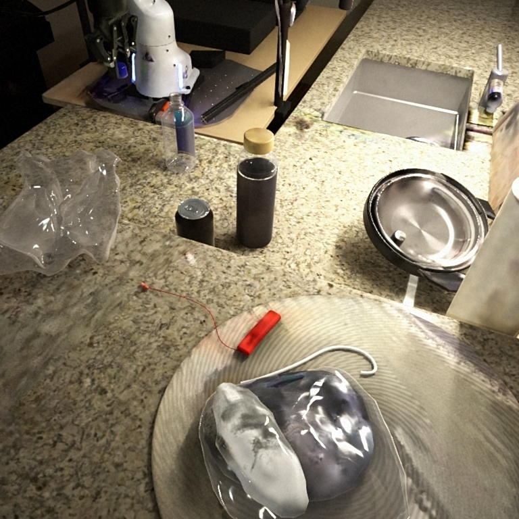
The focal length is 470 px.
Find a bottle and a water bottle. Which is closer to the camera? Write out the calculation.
Bottle: pixel (264, 180), depth ≈ 79.6 cm
Water bottle: pixel (173, 116), depth ≈ 98.3 cm
Compare the depths: 79.6 < 98.3
Answer: bottle
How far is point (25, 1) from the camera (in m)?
0.825
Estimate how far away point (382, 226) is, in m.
0.873
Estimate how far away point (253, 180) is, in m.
0.795
